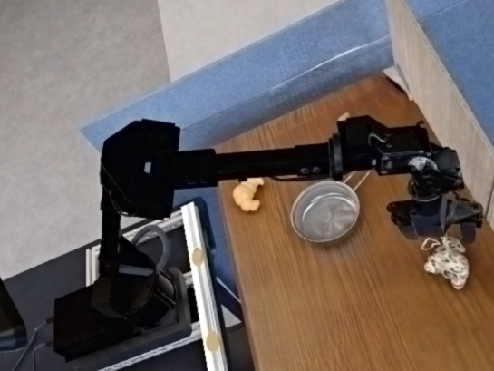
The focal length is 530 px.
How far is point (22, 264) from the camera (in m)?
2.050
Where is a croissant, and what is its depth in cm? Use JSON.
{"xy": [247, 190], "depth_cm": 83.8}
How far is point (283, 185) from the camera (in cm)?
84.6
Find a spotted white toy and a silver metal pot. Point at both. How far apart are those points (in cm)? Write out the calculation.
Spotted white toy: at (450, 254), depth ≈ 64.3 cm
Silver metal pot: at (312, 219), depth ≈ 78.8 cm
Gap across the image ≈ 15.0 cm
Depth gap = 78.8 - 64.3 = 14.5 cm
Distance = √(gap across the image² + depth gap²) = √(15.0² + 14.5²) = 20.9 cm
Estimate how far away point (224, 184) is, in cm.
89.6
